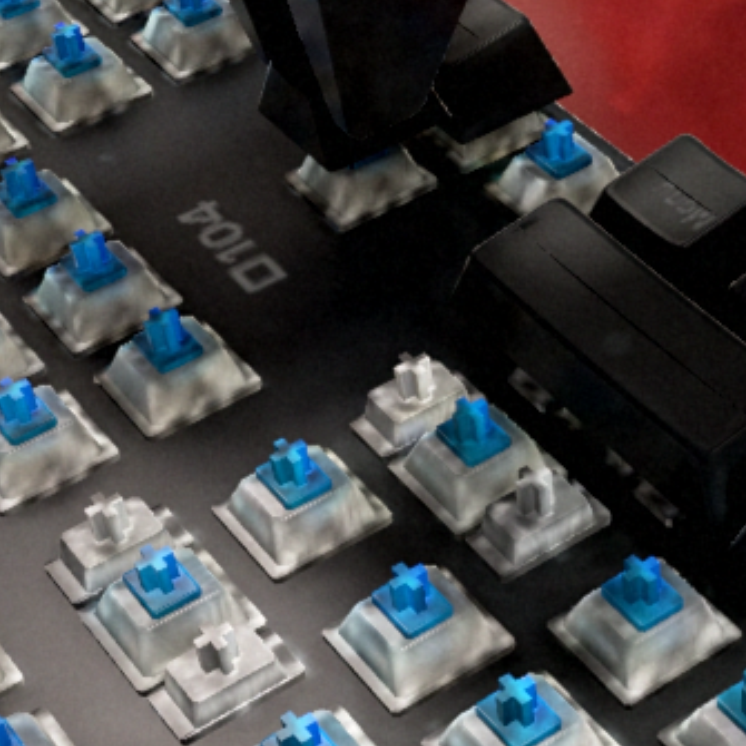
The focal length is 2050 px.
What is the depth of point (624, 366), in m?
0.222
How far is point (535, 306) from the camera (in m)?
0.230
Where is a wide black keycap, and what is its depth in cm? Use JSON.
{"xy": [666, 346], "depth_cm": 22.3}
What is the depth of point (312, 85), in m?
0.252
